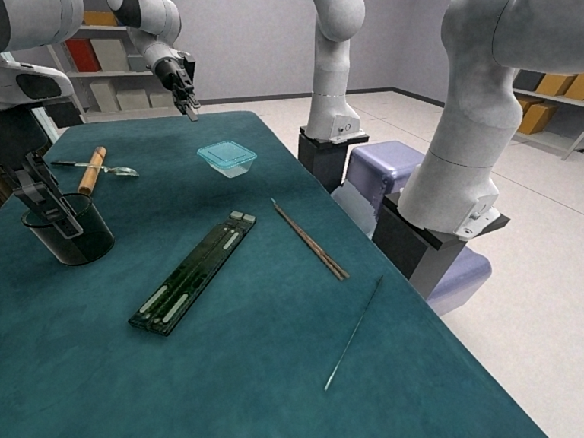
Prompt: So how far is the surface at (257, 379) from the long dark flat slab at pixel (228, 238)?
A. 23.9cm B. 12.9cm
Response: A

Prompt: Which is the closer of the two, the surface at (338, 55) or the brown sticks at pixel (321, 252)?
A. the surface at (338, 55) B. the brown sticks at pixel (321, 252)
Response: B

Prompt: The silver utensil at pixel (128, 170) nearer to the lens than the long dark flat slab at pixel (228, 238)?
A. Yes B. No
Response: B

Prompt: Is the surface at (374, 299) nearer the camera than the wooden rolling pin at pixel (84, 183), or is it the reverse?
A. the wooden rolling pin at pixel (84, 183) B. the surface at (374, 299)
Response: B

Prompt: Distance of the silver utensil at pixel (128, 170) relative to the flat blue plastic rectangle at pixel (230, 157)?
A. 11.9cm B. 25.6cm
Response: B

